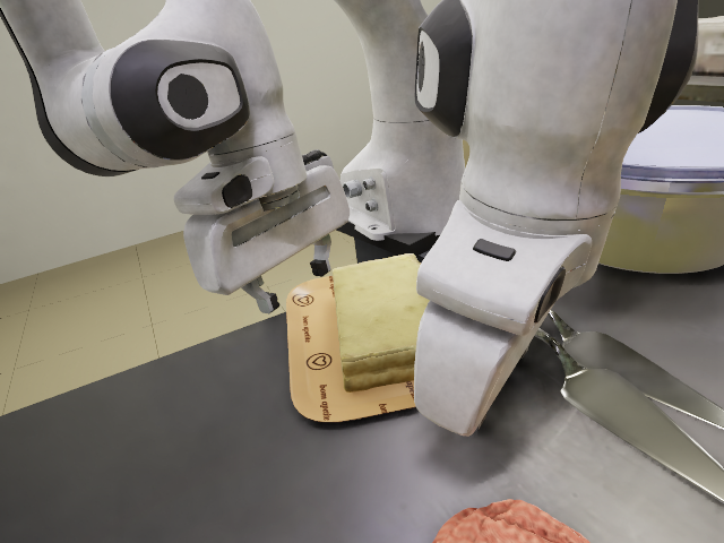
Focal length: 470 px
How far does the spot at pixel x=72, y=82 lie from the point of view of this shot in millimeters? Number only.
369

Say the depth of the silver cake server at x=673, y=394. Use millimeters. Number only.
343

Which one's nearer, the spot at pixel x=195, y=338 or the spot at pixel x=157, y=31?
spot at pixel x=157, y=31

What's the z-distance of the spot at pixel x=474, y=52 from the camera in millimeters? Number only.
255

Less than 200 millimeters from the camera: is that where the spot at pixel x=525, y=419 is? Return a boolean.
false

